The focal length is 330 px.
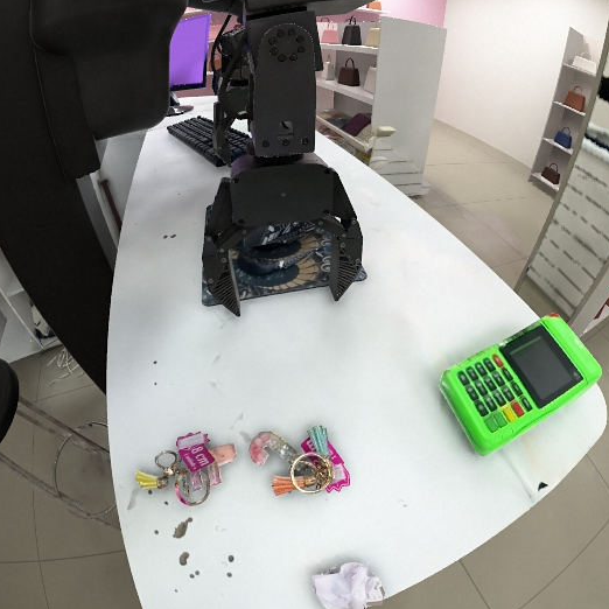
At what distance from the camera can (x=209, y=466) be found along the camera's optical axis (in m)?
0.222

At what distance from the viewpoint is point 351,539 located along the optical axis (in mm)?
186

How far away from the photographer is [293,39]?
15.7cm

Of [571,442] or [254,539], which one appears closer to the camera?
[254,539]

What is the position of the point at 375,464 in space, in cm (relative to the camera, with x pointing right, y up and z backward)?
(5.1, -12.0, -22.5)

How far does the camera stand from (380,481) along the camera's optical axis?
215 mm

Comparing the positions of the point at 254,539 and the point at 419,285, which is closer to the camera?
the point at 254,539

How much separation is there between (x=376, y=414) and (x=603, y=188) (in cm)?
102.9

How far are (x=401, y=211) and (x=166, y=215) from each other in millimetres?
374

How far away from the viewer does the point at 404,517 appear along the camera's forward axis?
0.636ft

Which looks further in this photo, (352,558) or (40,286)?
(40,286)

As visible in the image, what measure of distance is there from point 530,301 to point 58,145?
1457 millimetres

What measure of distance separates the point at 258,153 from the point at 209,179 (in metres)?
0.438

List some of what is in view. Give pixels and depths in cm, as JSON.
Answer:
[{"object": "green card terminal", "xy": [550, 375], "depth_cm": 21.3}, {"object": "key chain", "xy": [317, 452], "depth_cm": 22.3}]

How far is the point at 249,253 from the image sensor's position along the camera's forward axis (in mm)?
407

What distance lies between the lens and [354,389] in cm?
27.3

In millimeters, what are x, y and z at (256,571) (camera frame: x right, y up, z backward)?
(-39, -177, -172)

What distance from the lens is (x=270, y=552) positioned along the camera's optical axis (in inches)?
7.16
